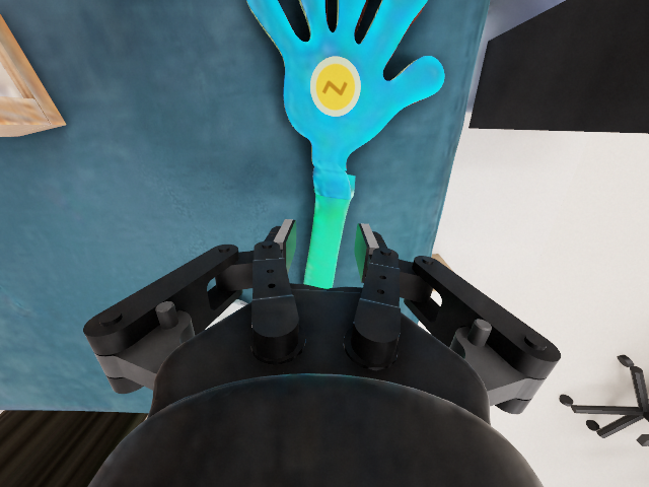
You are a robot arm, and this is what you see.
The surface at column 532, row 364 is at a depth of 0.067 m.
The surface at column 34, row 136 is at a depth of 0.198 m.
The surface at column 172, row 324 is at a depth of 0.077 m.
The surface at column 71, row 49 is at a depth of 0.172 m.
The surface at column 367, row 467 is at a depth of 0.022 m.
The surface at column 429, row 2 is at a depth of 0.158 m.
